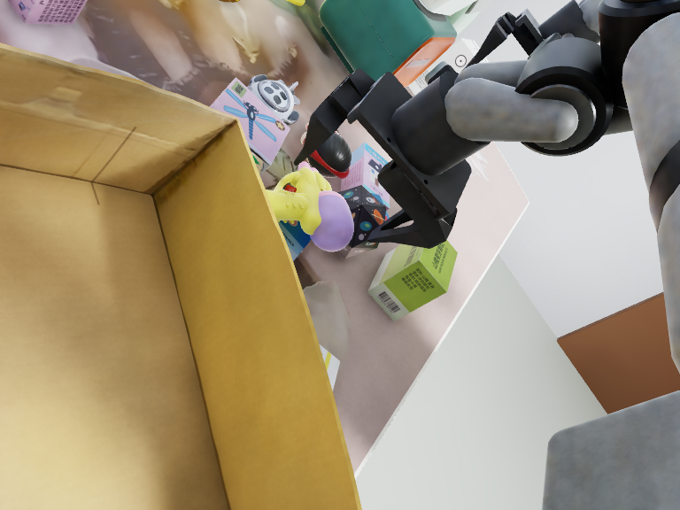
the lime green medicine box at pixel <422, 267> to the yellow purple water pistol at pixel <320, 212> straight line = 122 millimetres.
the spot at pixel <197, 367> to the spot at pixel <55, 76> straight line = 192 millimetres.
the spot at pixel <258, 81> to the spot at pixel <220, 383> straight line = 320 millimetres.
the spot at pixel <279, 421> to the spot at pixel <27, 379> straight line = 135 millimetres.
